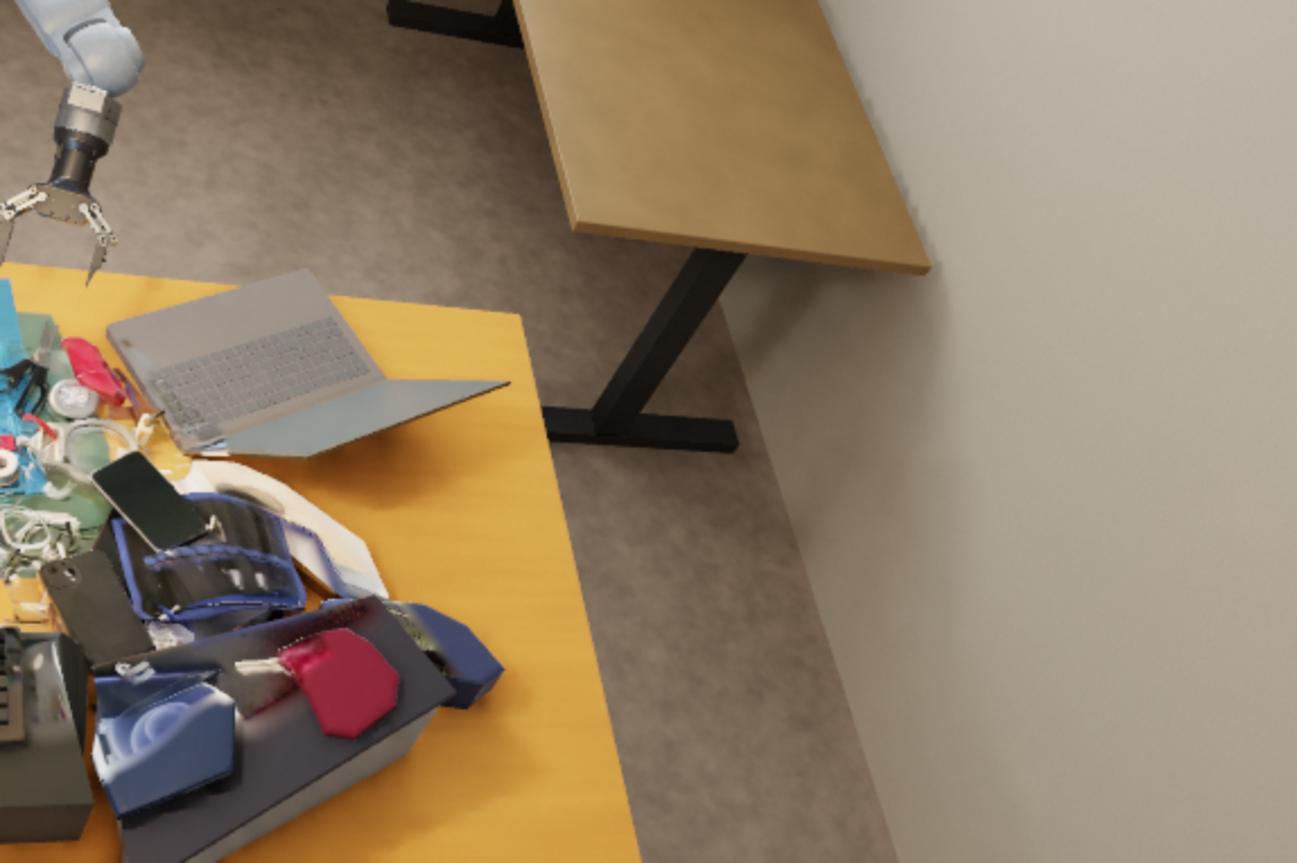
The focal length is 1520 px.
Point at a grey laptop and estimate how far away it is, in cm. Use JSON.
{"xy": [199, 358], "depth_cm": 210.7}
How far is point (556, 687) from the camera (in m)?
2.026
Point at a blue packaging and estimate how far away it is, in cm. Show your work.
Pixel: (161, 755)
Endpoints: (95, 766), (234, 720)
Apparent span = sqrt((234 - 95)**2 + (766 - 720)**2) = 146 px
Physical span ~ 15.4 cm
Depth = focal length * physical span / apparent span = 1520 * 15.4 / 146 = 160.3 cm
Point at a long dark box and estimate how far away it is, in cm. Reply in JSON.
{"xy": [270, 735], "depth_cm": 171.4}
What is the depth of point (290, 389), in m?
2.133
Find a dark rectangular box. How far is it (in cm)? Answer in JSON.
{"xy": [46, 764], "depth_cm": 160.1}
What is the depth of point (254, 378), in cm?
212.1
